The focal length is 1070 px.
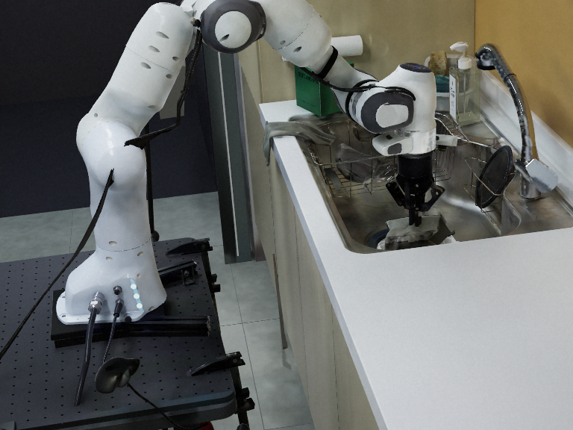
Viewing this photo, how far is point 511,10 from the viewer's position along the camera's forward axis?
8.784 ft

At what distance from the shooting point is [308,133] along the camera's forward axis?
276.1 cm

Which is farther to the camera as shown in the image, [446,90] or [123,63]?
[446,90]

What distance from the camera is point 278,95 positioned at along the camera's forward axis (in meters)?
2.987

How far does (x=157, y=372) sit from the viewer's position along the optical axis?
2.005 m

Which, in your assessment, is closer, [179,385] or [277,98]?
[179,385]

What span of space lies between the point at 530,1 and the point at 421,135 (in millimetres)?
554

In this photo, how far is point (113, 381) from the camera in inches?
69.51

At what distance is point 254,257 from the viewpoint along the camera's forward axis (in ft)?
13.146

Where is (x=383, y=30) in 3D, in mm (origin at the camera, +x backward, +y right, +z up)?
(-2953, 268, 508)

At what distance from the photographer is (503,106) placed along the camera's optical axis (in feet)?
9.139

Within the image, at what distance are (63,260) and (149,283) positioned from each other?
38.6 centimetres

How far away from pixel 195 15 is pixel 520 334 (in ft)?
2.711

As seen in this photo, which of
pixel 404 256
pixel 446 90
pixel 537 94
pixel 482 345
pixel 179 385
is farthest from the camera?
pixel 446 90

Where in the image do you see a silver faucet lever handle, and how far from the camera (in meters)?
(537,174), 2.224 meters

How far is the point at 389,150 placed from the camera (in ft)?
7.307

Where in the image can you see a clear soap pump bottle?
[468, 82]

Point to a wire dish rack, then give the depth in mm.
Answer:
(324, 176), 2801 mm

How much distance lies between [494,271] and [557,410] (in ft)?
1.464

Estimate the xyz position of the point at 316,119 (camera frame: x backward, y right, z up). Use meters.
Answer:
(-2.879, 0.081, 0.257)
